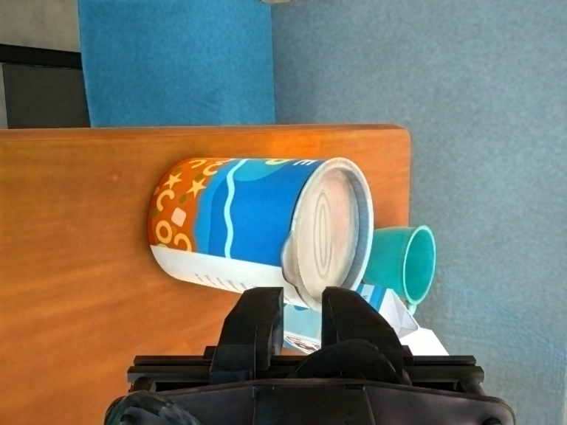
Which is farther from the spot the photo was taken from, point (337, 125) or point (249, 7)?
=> point (249, 7)
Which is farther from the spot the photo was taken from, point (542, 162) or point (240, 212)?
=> point (542, 162)
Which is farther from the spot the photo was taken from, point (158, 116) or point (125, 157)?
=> point (158, 116)
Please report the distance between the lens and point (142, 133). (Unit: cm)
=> 25.0 cm
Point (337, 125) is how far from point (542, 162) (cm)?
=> 28.0 cm
